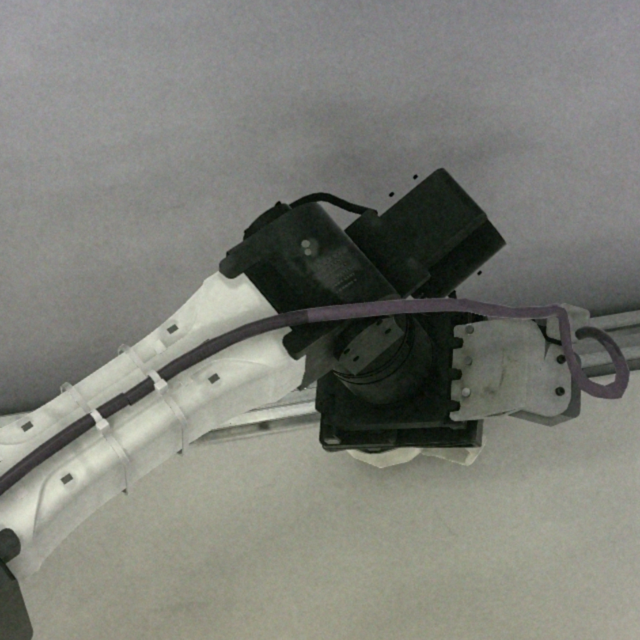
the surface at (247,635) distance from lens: 118.0 centimetres.
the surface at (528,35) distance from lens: 92.1 centimetres.
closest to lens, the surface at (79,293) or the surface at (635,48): The surface at (635,48).
